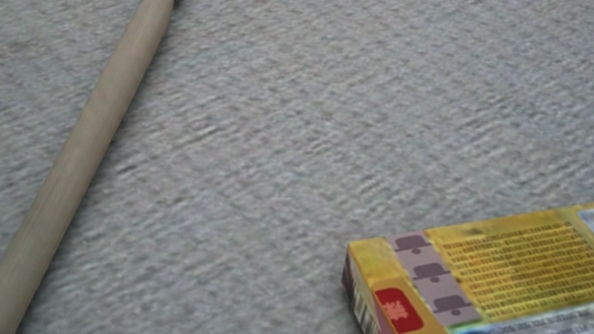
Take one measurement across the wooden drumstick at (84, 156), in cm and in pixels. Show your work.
Real size ≈ 1.4 cm
Edges: (64, 145), (98, 164)
Size in pixels = sqrt((98 - 64)^2 + (164 - 145)^2) = 39 px
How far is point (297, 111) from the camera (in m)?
0.535
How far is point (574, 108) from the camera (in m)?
0.567
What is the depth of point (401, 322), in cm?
41.7
